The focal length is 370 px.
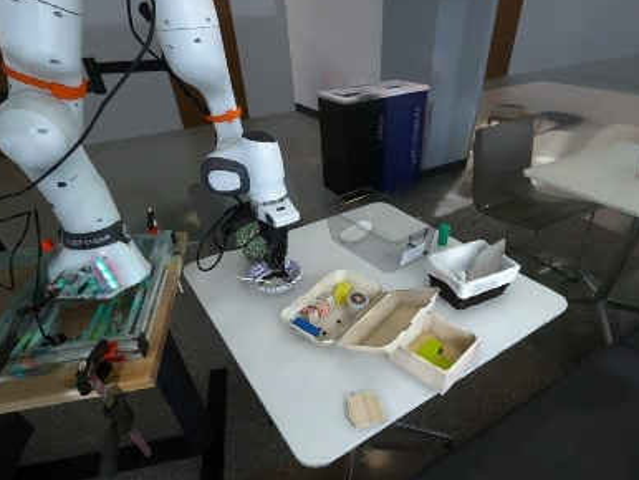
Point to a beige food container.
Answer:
(389, 326)

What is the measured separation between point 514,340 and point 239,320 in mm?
639

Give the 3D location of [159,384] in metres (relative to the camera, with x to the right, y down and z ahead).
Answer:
(-0.460, 0.455, 1.058)

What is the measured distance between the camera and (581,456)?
74.1cm

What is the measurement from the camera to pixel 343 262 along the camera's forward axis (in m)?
1.091

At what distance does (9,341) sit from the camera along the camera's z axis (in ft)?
2.247

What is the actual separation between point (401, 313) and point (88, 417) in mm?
1477

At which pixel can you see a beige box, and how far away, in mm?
(452, 335), 750 mm

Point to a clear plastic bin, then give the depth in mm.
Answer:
[391, 244], 941 mm

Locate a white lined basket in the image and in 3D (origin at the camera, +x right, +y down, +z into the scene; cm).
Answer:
(441, 268), at (30.2, 9.4, 87.6)

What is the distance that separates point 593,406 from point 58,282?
130.2cm

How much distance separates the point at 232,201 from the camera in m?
1.616

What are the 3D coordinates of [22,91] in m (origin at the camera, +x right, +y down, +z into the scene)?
(-0.506, -0.227, 0.751)

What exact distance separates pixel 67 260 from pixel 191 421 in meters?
0.648

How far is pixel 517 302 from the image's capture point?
0.877 meters

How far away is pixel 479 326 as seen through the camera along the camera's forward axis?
0.809m

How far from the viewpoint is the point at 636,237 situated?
1549 mm

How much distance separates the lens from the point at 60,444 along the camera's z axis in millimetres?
1404
